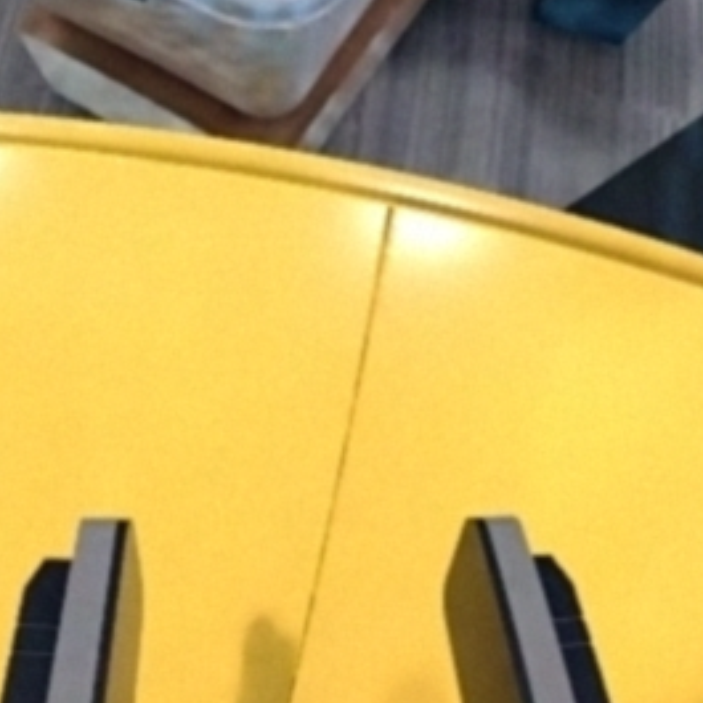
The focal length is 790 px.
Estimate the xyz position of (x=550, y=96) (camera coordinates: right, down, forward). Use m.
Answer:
(0.291, -0.369, 1.083)

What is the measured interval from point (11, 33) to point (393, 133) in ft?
1.845

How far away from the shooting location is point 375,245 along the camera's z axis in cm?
25.1

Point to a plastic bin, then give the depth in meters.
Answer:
(229,30), 0.594 meters

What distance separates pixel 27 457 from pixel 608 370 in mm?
192

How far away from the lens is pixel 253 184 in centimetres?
24.9

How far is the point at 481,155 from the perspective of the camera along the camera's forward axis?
106.3 cm

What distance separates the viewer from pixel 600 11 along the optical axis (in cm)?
102.2

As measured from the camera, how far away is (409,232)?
253mm

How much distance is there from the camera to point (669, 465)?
257mm

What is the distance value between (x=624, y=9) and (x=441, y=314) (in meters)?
0.953

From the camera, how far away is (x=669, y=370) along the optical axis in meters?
0.259

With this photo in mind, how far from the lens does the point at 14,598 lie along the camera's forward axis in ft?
0.753

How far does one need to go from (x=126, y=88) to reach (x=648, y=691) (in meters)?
0.799

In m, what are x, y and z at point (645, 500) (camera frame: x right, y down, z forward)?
(0.102, 0.048, 0.255)
